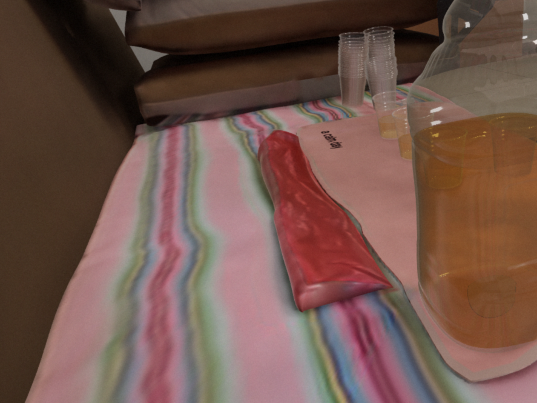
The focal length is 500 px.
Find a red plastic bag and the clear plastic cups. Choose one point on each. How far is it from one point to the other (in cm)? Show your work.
Red plastic bag: pixel (306, 226), depth ≈ 59.5 cm
Clear plastic cups: pixel (361, 37), depth ≈ 104.4 cm
Offset across the image ≈ 38.4 cm
Depth offset = 104.4 − 59.5 = 44.9 cm
Distance = √(offset across the image² + depth offset²) = √(38.4² + 44.9²) = 59.1 cm
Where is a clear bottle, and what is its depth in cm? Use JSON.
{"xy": [511, 269], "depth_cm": 35.9}
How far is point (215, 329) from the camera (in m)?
0.45
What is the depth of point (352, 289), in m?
0.47
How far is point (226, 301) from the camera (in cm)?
49.0
